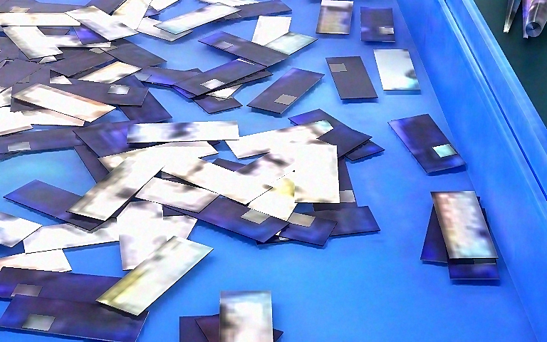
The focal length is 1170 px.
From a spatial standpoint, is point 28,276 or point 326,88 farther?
point 326,88

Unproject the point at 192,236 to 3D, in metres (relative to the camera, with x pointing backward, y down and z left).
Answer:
(-0.309, 0.017, 0.021)

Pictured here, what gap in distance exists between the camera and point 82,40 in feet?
1.376

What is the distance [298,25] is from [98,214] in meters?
0.154

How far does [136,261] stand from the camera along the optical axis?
295 mm

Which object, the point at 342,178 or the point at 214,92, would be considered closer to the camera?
the point at 342,178

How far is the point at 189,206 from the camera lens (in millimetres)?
318

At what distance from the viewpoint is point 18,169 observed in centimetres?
34.0

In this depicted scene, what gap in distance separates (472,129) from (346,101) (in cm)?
5.7

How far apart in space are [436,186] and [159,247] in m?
0.084

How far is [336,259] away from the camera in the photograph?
300 mm

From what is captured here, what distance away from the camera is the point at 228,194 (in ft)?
1.061

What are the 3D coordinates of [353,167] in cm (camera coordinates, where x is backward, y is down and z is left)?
(-34.3, -0.1, -2.3)

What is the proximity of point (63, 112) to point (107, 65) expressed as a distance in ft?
0.137

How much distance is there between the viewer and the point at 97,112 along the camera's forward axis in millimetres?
364

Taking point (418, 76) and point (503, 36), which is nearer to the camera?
point (418, 76)

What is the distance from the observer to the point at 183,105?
0.378 m
